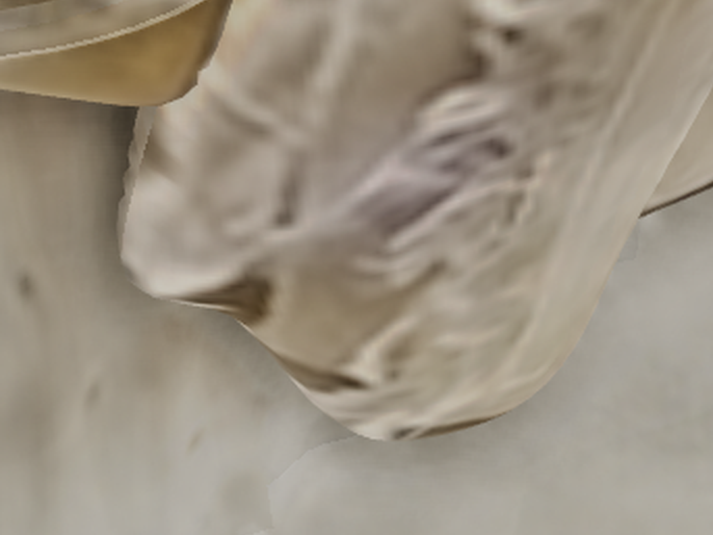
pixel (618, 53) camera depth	149 millimeters
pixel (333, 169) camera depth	149 millimeters
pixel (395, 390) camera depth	185 millimeters
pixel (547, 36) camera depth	141 millimeters
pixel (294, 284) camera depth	163 millimeters
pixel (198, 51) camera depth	142 millimeters
